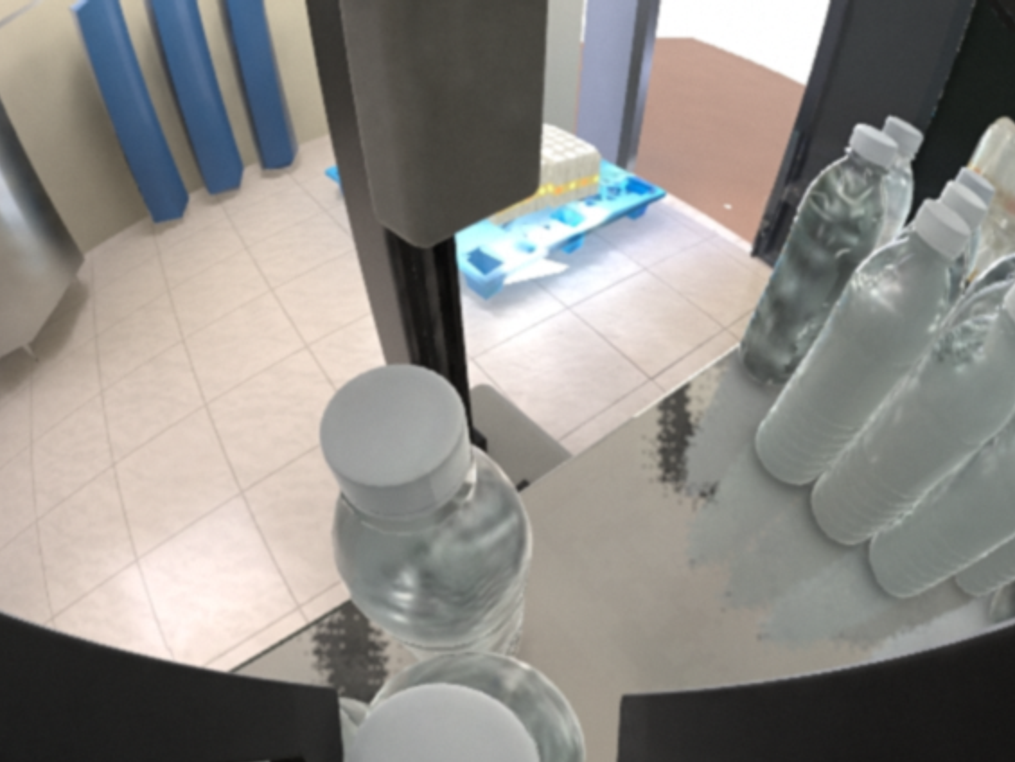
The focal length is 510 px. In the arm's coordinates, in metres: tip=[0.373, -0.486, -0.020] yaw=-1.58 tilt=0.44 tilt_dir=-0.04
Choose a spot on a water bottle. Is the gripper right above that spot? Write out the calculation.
Water bottle: at (899, 299)
Going straight down, the gripper lands at: (480, 736)
Offset right in the image ≈ 0.187 m
Offset up in the image ≈ 0.156 m
Image right, in the arm's axes = (cos(yaw), sin(yaw)) = (cos(-1.58), sin(-1.58)) = (-0.009, -1.000)
Image up, in the arm's axes = (-sin(yaw), cos(yaw)) = (1.000, -0.009)
Move = offset right × image right + offset up × image up = 0.187 × (-0.009, -1.000) + 0.156 × (1.000, -0.009) = (0.154, -0.188) m
Goal = tip + move = (0.373, -0.486) + (0.154, -0.188) = (0.527, -0.674) m
Distance to move = √(0.154² + (-0.188)²) = 0.243 m
Lined up (within 0.02 m)? 0.243 ≥ 0.02, so no
